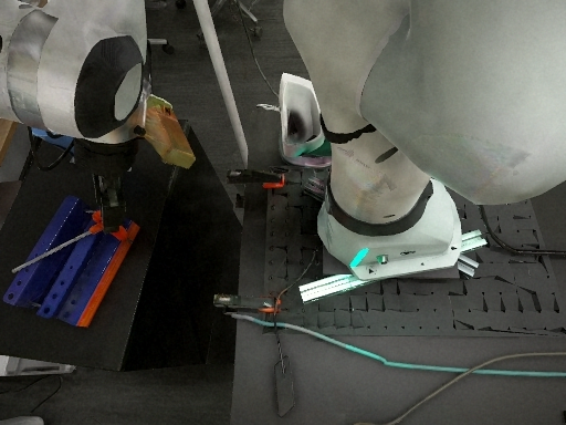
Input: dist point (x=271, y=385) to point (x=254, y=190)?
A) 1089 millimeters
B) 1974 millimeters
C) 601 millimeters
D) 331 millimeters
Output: D
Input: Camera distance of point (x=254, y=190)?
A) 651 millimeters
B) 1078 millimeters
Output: A
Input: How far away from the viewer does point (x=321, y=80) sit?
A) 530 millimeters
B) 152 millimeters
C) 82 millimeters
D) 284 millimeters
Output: D
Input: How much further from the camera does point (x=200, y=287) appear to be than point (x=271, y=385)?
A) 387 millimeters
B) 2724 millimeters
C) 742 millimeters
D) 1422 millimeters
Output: A
